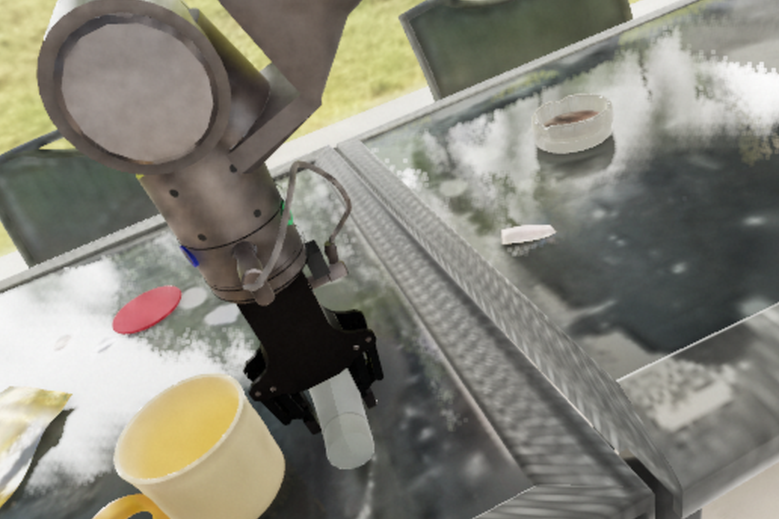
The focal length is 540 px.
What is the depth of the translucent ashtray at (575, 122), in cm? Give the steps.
True size ≈ 10.3 cm
Opposite edges: (531, 131), (614, 115)
Size in pixels = sqrt((614 - 531)^2 + (131 - 115)^2) = 85 px
Depth = focal length * true size / size in pixels = 540 * 10.3 / 85 = 65.4 cm
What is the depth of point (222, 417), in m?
0.433
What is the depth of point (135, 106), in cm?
21.0
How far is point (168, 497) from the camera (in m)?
0.350
